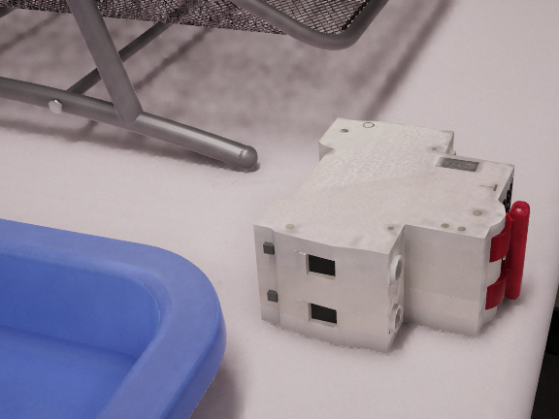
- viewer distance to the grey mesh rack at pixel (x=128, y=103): 362mm
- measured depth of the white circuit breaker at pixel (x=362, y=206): 264mm
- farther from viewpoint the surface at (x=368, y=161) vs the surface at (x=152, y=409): The surface at (x=368, y=161)
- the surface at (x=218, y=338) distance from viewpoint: 230mm
